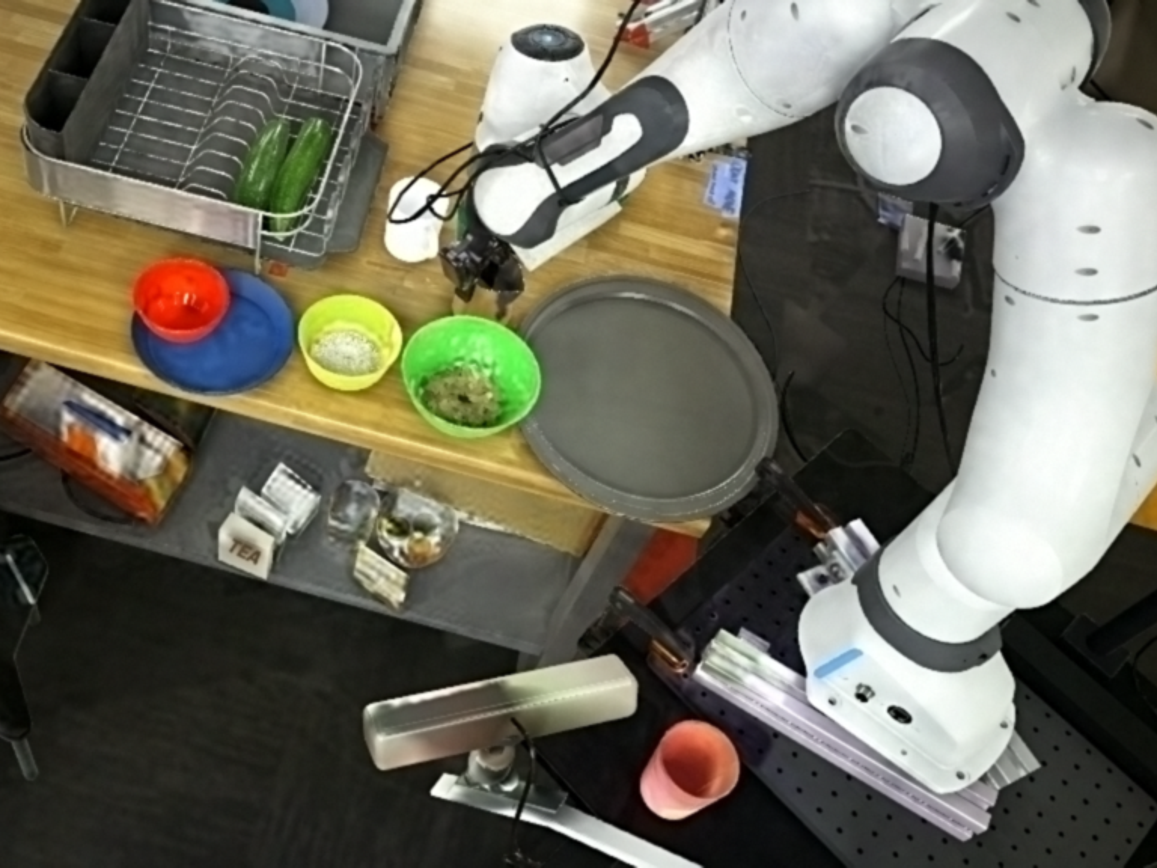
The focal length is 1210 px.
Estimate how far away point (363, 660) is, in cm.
203.6
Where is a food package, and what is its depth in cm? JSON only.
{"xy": [56, 404], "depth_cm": 197.4}
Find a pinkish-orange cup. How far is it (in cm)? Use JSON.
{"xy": [710, 757], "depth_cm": 116.2}
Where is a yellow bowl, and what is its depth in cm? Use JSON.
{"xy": [380, 324], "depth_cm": 142.9}
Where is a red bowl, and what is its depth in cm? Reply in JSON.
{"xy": [160, 297], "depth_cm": 141.8}
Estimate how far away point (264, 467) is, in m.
2.034
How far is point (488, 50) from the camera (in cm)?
177.0
